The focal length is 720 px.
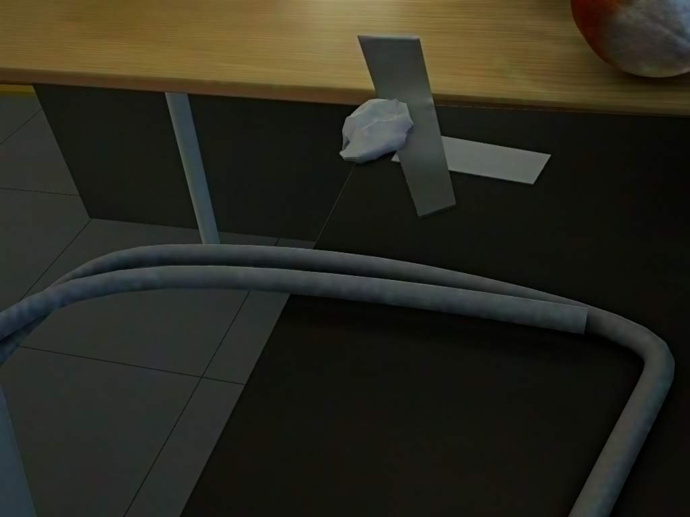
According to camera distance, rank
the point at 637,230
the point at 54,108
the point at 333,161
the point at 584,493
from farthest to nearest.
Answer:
the point at 54,108, the point at 333,161, the point at 637,230, the point at 584,493

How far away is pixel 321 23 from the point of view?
1.492ft

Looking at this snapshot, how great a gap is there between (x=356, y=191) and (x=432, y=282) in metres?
0.063

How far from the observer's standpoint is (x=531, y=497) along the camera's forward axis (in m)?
0.164

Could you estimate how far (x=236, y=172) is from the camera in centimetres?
187.9

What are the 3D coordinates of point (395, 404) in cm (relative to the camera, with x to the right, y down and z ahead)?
(1.3, 3.8, 18.8)

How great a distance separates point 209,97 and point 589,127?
1.563m

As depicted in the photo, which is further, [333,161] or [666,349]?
[333,161]

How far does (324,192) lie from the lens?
1.837 meters

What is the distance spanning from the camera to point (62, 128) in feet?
6.417

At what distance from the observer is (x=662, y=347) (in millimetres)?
184

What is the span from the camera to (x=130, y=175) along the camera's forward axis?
199.8 centimetres

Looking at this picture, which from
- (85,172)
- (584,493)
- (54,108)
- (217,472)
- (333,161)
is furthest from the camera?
(85,172)

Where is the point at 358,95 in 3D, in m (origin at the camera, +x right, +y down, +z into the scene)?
(0.007, -0.088, 0.385)

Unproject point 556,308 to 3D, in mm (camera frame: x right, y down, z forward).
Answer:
(56, 13, 190)

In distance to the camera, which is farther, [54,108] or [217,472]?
[54,108]

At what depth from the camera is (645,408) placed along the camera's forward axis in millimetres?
171

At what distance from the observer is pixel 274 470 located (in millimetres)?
177

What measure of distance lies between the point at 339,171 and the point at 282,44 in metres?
1.344

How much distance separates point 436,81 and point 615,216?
0.168 m

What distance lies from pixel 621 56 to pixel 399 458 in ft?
0.800

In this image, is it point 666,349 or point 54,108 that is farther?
point 54,108

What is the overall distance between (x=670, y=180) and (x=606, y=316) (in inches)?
3.22
